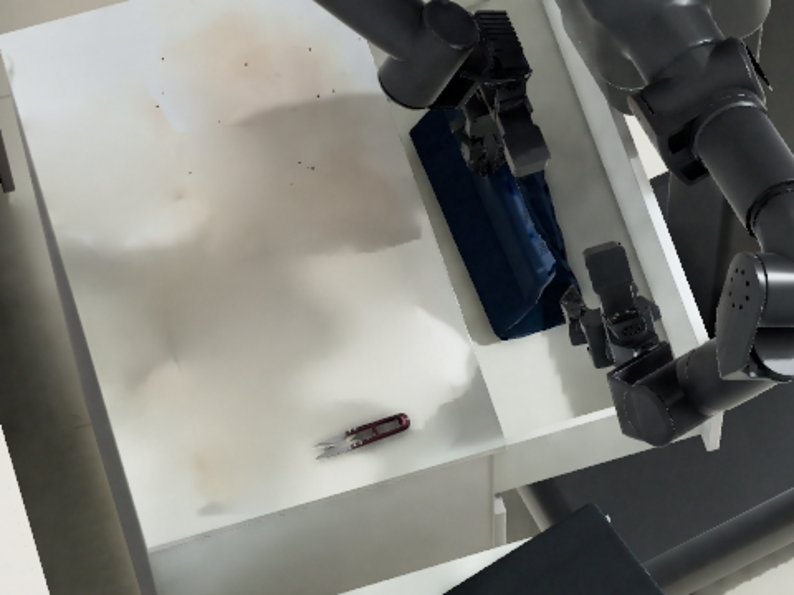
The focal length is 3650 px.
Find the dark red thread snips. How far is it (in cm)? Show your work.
Position in the image: (339, 443)
Endpoints: (332, 446), (410, 420)
Apparent span = sqrt((410 - 332)**2 + (446 - 420)**2) = 82 px
Actual span ~ 9.5 cm
Depth = focal length * actual span / apparent span = 3650 * 9.5 / 82 = 422.9 cm
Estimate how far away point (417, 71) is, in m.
4.200
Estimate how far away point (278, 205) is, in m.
4.417
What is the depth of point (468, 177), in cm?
456.6
